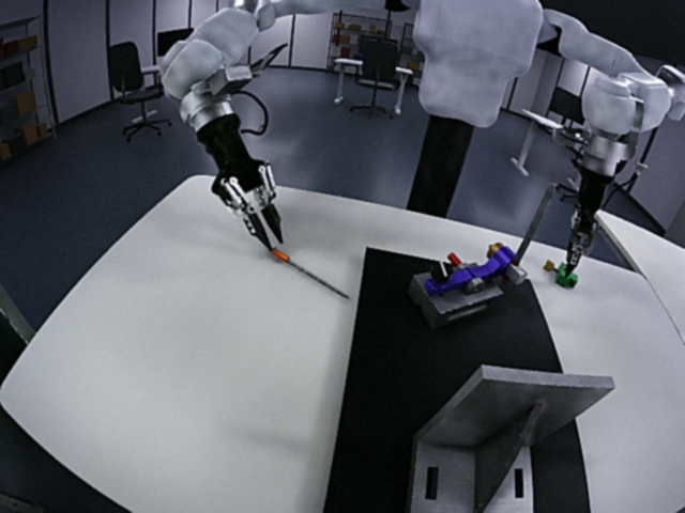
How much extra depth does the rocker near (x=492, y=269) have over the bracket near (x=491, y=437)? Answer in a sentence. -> Relative to the camera, the rocker near (x=492, y=269) is deeper than the bracket near (x=491, y=437) by 16.3 cm.
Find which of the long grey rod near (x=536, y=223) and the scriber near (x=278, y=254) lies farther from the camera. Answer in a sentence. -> Ranking the long grey rod near (x=536, y=223) and the scriber near (x=278, y=254) by depth, the farther comes out as the scriber.
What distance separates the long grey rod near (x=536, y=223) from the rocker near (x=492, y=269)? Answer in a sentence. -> The direct distance between the long grey rod near (x=536, y=223) and the rocker near (x=492, y=269) works out to 8.6 cm.
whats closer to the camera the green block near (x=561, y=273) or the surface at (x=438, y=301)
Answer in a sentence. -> Comparing the green block near (x=561, y=273) and the surface at (x=438, y=301), the smaller distance from the camera belongs to the surface at (x=438, y=301).
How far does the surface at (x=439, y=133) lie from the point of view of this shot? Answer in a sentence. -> The surface at (x=439, y=133) is at a depth of 72.8 cm.
